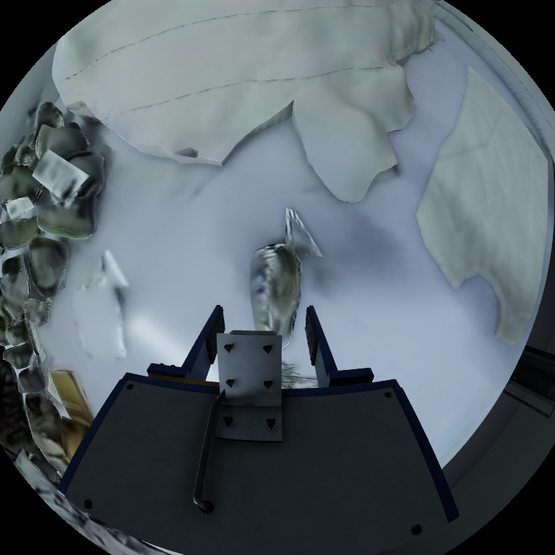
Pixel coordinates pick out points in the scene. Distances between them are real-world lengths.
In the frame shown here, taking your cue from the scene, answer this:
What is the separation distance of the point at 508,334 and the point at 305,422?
446mm

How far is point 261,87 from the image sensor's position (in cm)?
18.4

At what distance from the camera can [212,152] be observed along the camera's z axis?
0.220 meters

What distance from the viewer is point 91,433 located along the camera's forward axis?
0.189ft

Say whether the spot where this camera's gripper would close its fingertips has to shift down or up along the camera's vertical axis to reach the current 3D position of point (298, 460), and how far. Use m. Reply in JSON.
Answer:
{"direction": "down", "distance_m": 0.031}

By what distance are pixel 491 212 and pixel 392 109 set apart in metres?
0.231

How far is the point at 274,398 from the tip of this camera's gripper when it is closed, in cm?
11.6

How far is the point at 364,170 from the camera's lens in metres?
0.233

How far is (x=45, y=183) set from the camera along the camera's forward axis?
14.6cm

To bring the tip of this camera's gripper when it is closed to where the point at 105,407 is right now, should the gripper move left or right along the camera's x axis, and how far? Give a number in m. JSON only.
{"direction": "left", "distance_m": 0.074}

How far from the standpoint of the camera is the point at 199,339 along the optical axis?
0.488ft

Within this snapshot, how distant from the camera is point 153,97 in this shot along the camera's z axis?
174mm

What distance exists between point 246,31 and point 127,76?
0.154 meters

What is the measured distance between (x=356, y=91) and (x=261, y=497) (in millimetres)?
360

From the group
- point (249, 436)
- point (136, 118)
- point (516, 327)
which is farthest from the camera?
point (516, 327)

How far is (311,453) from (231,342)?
0.056 m

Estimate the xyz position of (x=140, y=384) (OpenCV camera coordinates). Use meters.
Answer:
(-0.073, 0.057, 0.094)

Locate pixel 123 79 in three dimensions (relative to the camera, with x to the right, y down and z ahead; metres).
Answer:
(-0.195, -0.250, 0.150)

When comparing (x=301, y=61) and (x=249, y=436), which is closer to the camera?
(x=249, y=436)

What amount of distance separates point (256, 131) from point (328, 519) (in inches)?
12.62

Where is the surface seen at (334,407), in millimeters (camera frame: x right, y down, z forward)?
(26, 59, 88)

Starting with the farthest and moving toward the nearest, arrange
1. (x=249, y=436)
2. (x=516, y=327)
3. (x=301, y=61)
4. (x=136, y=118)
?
(x=516, y=327) > (x=136, y=118) > (x=301, y=61) > (x=249, y=436)

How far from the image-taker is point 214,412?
77mm

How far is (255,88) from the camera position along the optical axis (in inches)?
7.28

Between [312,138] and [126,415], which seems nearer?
[126,415]

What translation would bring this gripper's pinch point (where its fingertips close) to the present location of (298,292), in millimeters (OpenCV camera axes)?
(34, -22, 35)

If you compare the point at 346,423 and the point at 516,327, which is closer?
the point at 346,423
